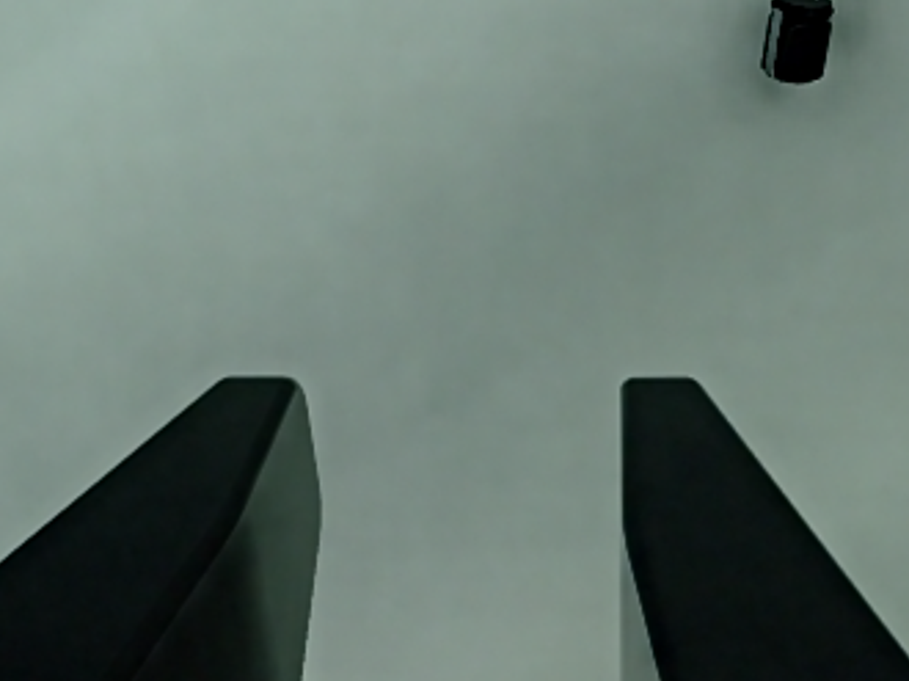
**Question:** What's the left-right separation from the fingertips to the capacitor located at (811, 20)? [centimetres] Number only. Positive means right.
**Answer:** 3

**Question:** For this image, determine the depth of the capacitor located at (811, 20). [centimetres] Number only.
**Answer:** 14

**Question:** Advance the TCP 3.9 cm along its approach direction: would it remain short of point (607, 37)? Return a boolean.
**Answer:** True

